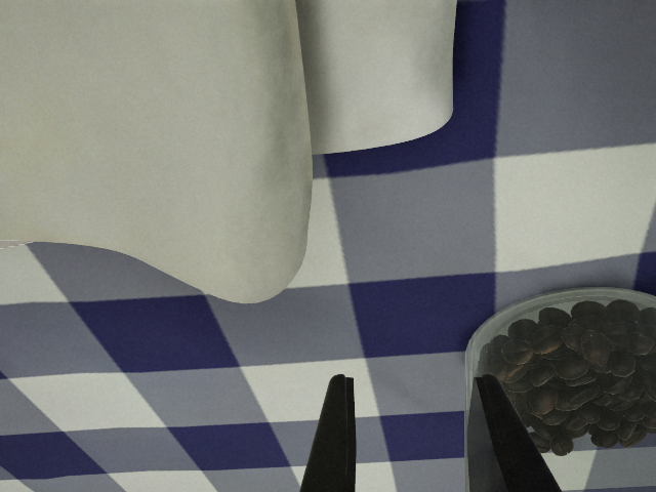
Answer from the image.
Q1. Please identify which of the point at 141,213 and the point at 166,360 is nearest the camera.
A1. Of the point at 141,213 and the point at 166,360, the camera is closer to the point at 141,213.

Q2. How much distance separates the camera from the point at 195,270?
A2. The distance from the camera to the point at 195,270 is 14.4 cm.

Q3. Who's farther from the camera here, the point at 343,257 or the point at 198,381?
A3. Comparing how far the point at 343,257 and the point at 198,381 are from the camera, the farther is the point at 198,381.

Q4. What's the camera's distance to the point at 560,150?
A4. The point at 560,150 is at a depth of 17.6 cm.

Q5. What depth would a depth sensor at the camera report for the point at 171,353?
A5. The z-distance from the camera to the point at 171,353 is 25.0 cm.

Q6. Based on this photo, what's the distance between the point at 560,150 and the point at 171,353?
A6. The distance separating the point at 560,150 and the point at 171,353 is roughly 13.7 cm.

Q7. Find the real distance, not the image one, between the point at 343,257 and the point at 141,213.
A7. The point at 343,257 and the point at 141,213 are 8.1 cm apart.

